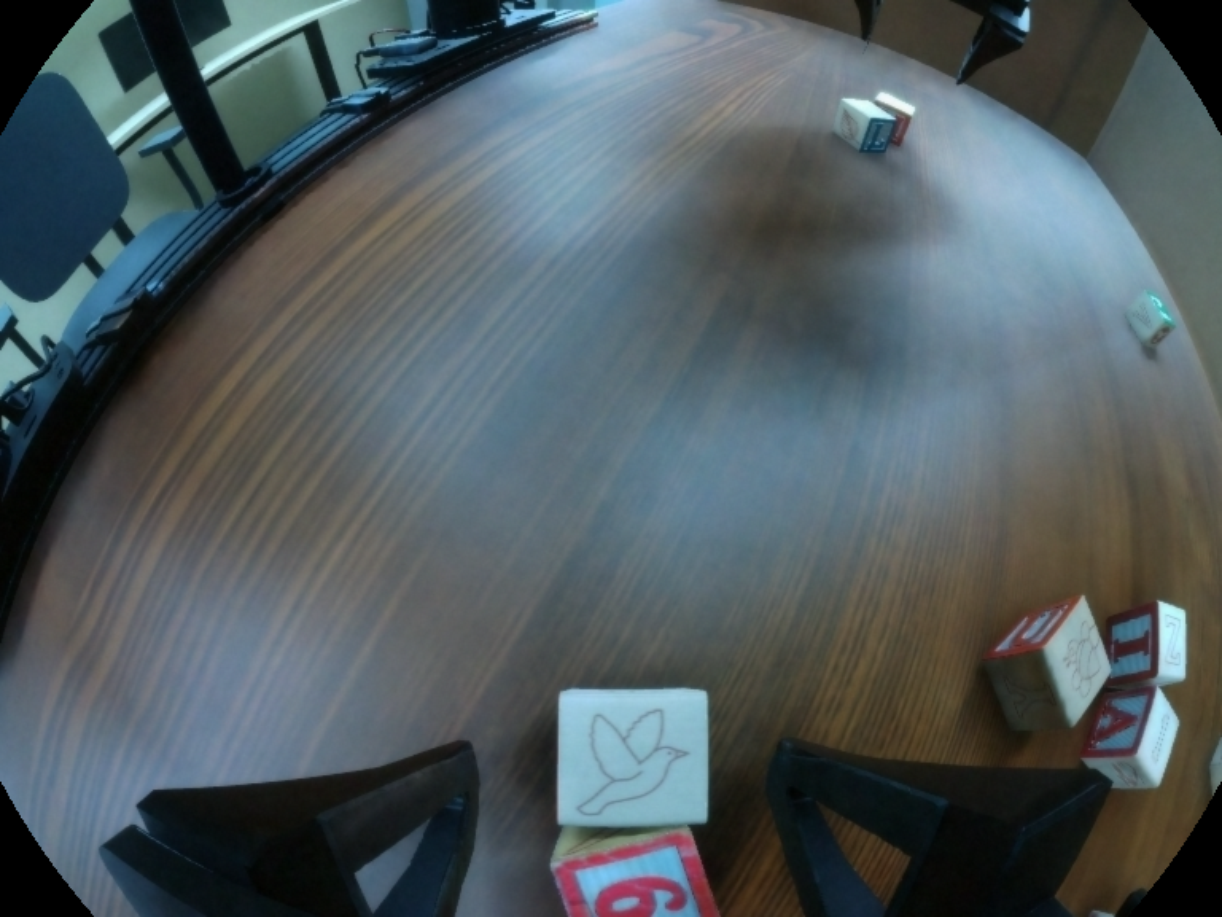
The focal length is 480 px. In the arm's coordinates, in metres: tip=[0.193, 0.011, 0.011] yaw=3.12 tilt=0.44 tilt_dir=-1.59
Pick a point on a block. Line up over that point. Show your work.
Block: at (1128, 314)
Going straight down, the gripper lands at: (624, 760)
Error right in the image: about 0.389 m
Error up in the image: about 0.205 m
Image right, in the arm's axes = (cos(yaw), sin(yaw)) = (cos(3.12), sin(3.12)) = (-1.000, 0.022)
Image up, in the arm's axes = (-sin(yaw), cos(yaw)) = (-0.022, -1.000)
Move = error right * image right + error up * image up = 0.389 * (-1.000, 0.022) + 0.205 * (-0.022, -1.000) = (-0.394, -0.196) m
Goal = tip + move = (0.193, 0.011) + (-0.394, -0.196) = (-0.201, -0.185) m
Length of the move = sqrt((-0.394)^2 + (-0.196)^2) = 0.440 m
Lined up already (within 0.02 m)? 0.440 >= 0.02, so no
